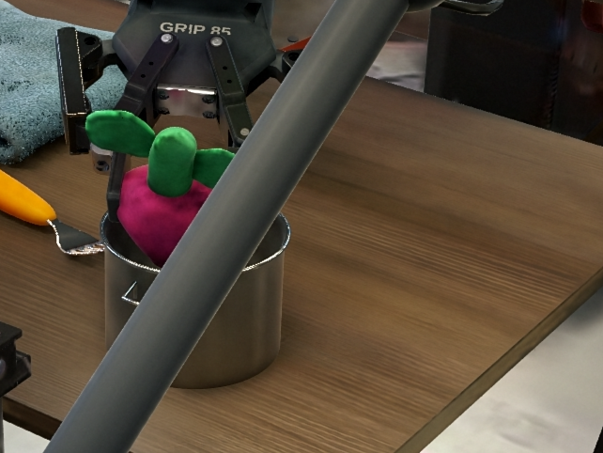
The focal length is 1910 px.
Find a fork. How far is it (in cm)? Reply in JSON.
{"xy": [68, 237], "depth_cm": 105.8}
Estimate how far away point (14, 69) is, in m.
1.22
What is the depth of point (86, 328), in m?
0.98
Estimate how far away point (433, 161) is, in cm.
117.9
